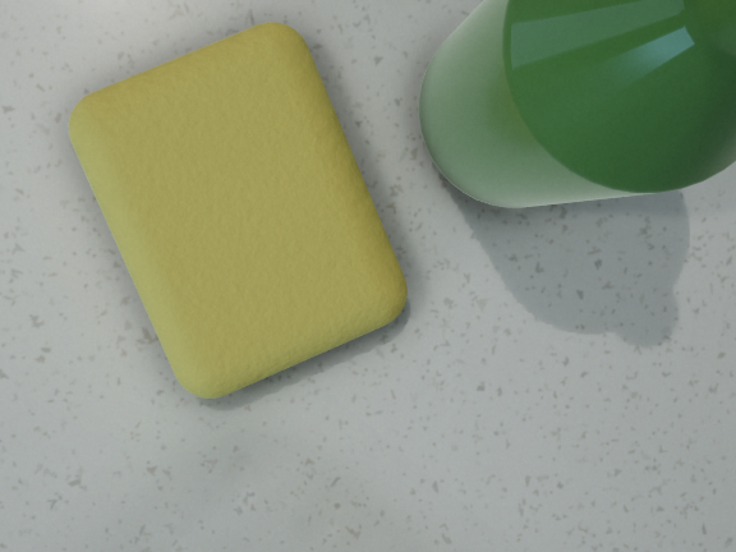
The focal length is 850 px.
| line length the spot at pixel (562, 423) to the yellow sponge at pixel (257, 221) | 137 mm |
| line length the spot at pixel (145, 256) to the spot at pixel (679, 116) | 166 mm |
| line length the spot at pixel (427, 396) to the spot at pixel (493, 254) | 57 mm |
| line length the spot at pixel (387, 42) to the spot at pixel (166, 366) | 139 mm |
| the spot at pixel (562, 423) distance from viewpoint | 319 mm |
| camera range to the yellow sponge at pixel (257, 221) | 274 mm |
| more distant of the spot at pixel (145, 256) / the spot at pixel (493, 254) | the spot at pixel (493, 254) |
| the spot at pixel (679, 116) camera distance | 179 mm |
